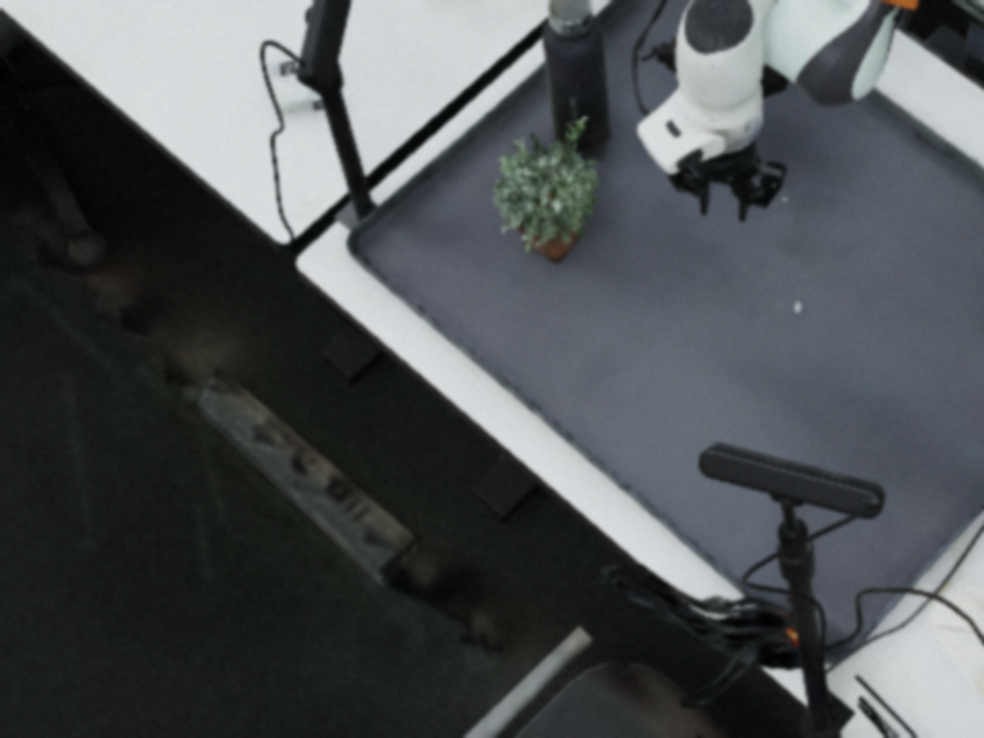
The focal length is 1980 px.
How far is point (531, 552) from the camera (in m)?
3.00
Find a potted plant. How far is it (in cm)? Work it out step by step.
Pixel: (546, 203)
Edge pixels: (500, 214), (598, 181)
Span in pixels = sqrt((598 - 500)^2 + (214 - 181)^2) = 103 px
True span: about 12.2 cm
Distance = focal length * true span / span in pixels = 1980 * 12.2 / 103 = 234.5 cm
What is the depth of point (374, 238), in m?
2.44
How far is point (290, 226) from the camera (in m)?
2.46
